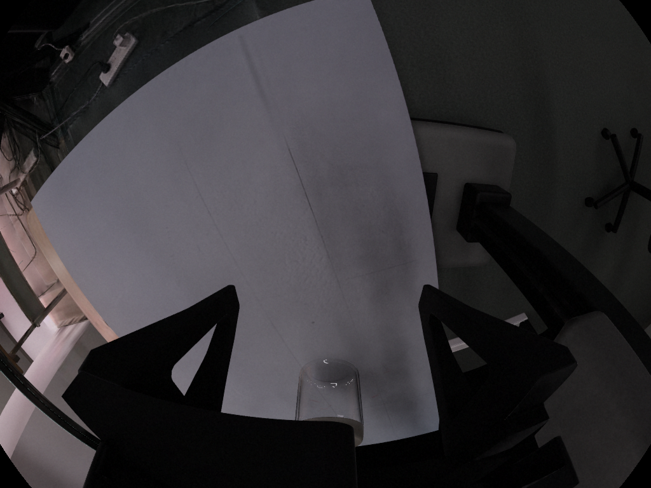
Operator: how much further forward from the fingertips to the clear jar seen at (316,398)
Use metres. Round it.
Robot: 0.05 m.
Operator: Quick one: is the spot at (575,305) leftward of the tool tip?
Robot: No.
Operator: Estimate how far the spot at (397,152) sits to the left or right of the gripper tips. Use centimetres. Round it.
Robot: 6 cm to the right.
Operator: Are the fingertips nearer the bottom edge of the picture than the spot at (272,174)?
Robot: Yes.
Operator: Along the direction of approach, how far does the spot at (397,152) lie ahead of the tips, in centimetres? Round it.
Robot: 12 cm.
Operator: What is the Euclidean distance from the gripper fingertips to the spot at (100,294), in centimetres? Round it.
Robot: 38 cm.
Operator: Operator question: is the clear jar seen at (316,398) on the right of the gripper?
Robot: No.
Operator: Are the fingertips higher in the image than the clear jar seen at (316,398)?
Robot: Yes.
